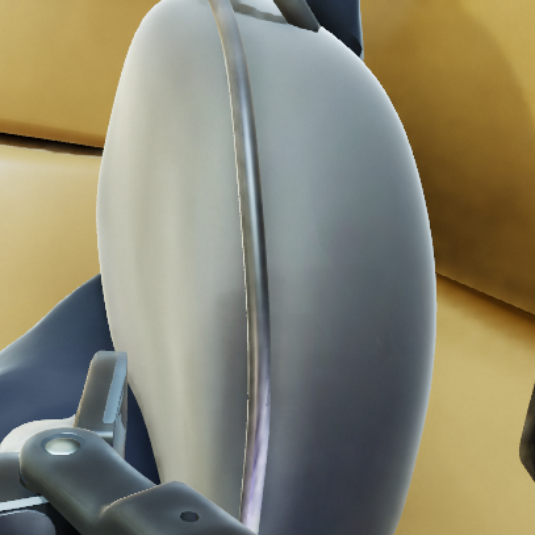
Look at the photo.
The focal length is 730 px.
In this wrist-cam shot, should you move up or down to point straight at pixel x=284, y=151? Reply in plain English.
For pointing at pixel x=284, y=151, the required shift in the wrist image is up.

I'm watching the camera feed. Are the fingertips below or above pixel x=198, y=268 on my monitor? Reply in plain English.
In the image, the fingertips are below pixel x=198, y=268.

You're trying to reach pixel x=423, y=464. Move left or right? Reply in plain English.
Pixel x=423, y=464 lies to the gripper's right.

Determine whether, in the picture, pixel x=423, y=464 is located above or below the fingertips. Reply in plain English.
In the picture, pixel x=423, y=464 is below the fingertips.

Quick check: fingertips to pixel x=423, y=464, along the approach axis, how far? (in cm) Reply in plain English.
The approach depth from the fingertips to pixel x=423, y=464 is about 8.6 centimeters.

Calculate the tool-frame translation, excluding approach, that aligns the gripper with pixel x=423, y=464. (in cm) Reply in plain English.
The sideways and vertical offset from the gripper's axis to pixel x=423, y=464 is 5.9 centimeters right and 7.8 centimeters down.

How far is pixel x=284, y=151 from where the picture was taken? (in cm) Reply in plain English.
The estimated depth of pixel x=284, y=151 from the camera is 16.9 centimeters.

